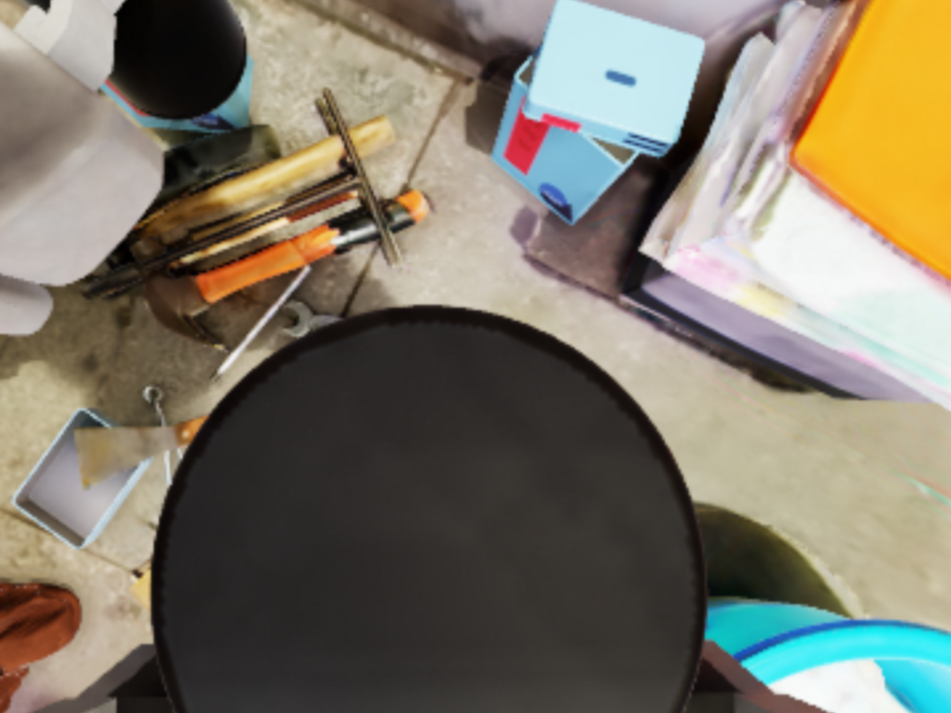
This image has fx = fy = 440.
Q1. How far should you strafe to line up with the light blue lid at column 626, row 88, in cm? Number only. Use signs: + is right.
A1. 14.4

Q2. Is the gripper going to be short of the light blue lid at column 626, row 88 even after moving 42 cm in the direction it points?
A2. no

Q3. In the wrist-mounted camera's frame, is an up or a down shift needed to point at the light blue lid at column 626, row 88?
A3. up

